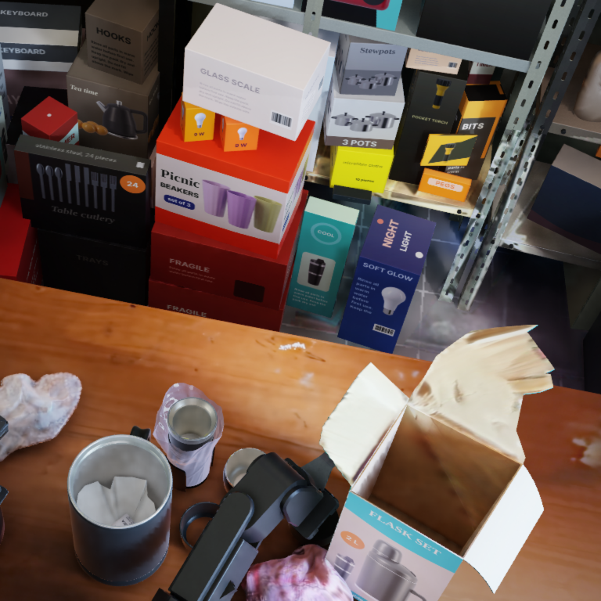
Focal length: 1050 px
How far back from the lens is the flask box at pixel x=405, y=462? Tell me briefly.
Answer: I'd estimate 1.48 meters.
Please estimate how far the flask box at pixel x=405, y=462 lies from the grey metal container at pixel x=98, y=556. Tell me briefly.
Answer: Close to 0.44 meters.
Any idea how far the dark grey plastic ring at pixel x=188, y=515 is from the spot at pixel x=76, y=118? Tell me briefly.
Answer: I'd say 1.42 meters.
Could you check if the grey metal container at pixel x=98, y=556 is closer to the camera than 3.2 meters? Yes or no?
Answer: Yes.
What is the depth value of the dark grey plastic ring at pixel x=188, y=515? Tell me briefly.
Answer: About 1.52 meters from the camera.
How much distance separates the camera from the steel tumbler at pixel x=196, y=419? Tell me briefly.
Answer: Approximately 1.51 meters.
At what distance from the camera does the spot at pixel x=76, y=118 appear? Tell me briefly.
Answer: That's 2.64 meters.
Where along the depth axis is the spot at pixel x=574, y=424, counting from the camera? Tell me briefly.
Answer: The depth is 1.71 meters.
